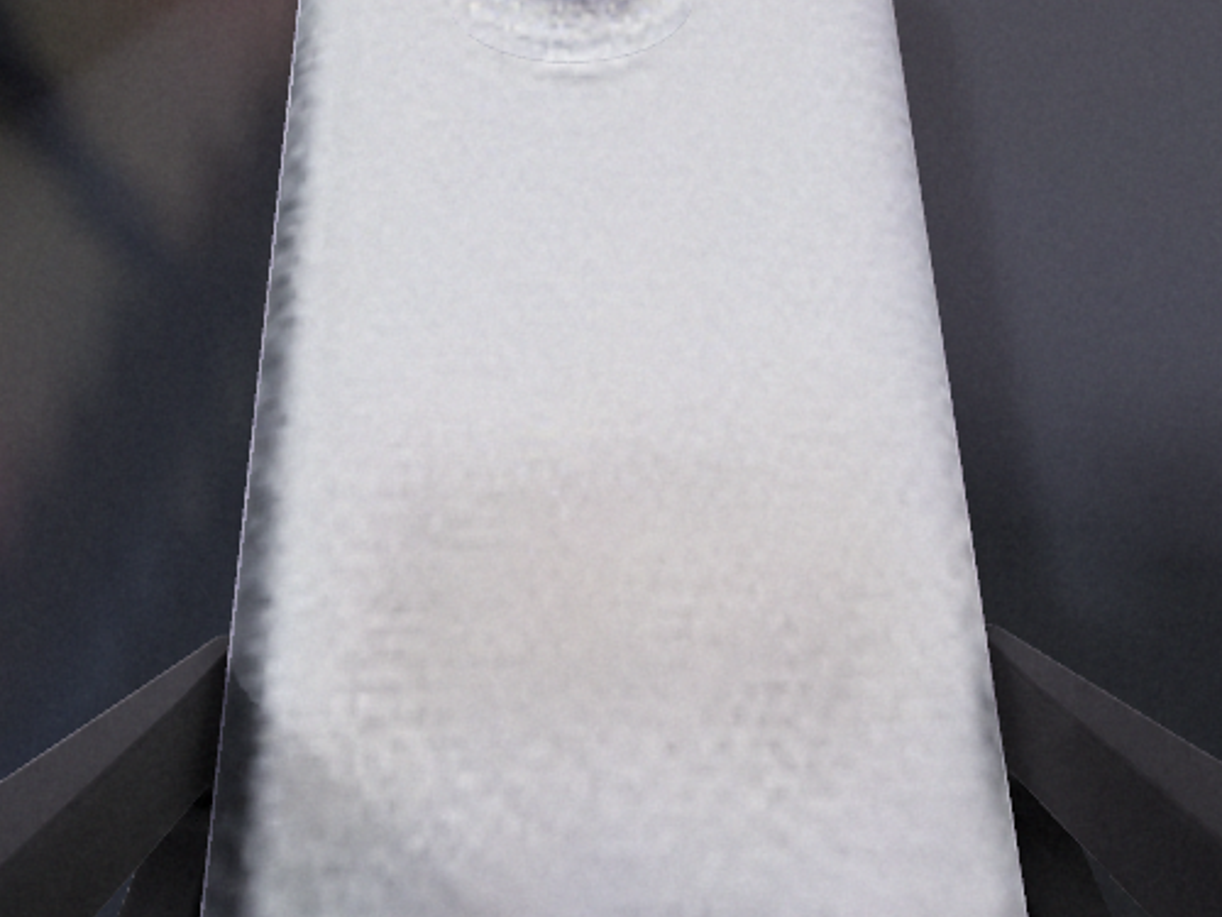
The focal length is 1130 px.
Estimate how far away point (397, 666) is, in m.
0.100
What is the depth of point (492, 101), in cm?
12.4
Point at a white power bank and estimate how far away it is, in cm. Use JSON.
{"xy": [739, 641], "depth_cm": 10.2}
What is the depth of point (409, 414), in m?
0.110
